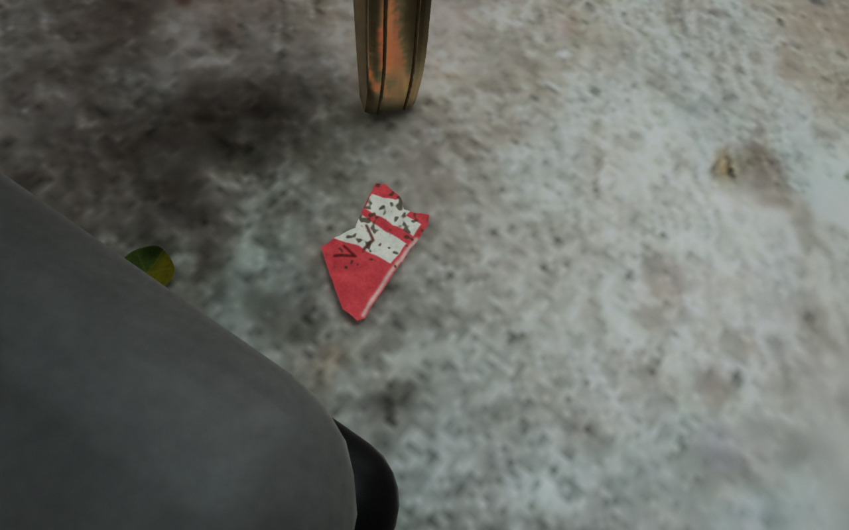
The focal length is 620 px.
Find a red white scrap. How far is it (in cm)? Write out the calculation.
Location: (357, 270)
Opposite edges: (343, 233), (396, 269)
Size in pixels = √((396 − 343)² + (269 − 233)²) = 64 px
True size ≈ 3.9 cm
Depth = focal length × true size ÷ size in pixels = 620 × 3.9 ÷ 64 = 37.8 cm
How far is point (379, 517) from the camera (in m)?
0.207
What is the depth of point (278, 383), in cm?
14.8
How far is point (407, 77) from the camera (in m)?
0.366
